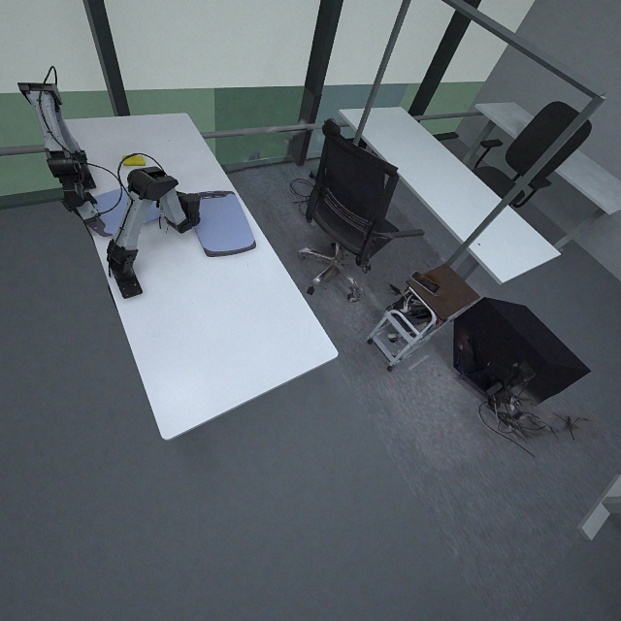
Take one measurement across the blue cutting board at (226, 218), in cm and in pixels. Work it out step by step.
Physical size ≈ 24.3 cm
Edge pixels: (196, 229), (244, 213)
Size in the image = √((244 − 196)² + (229 − 213)²) = 51 px
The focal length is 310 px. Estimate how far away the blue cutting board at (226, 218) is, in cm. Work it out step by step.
Depth = focal length × physical size / size in the image = 310 × 24.3 / 51 = 147.7 cm
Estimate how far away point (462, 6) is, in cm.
139.6
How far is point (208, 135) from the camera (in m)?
2.346
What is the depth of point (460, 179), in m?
2.210
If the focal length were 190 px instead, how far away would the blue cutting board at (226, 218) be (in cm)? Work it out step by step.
Depth = focal length × physical size / size in the image = 190 × 24.3 / 51 = 90.5 cm
